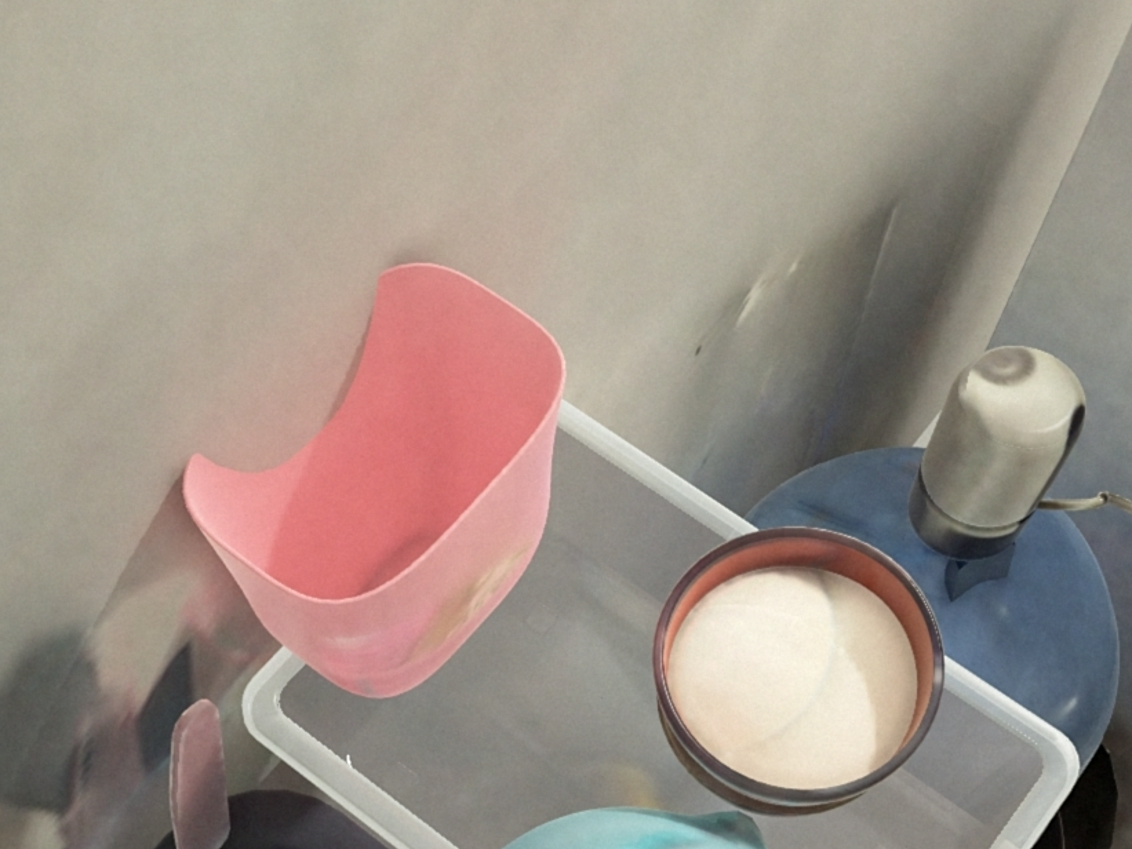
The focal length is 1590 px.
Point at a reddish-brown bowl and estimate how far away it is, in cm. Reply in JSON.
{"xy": [765, 637], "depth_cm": 67.3}
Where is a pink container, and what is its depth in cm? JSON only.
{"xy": [353, 534], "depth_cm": 69.2}
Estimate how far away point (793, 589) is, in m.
0.68
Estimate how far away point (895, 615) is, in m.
0.68
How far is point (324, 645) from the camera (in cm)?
57.7
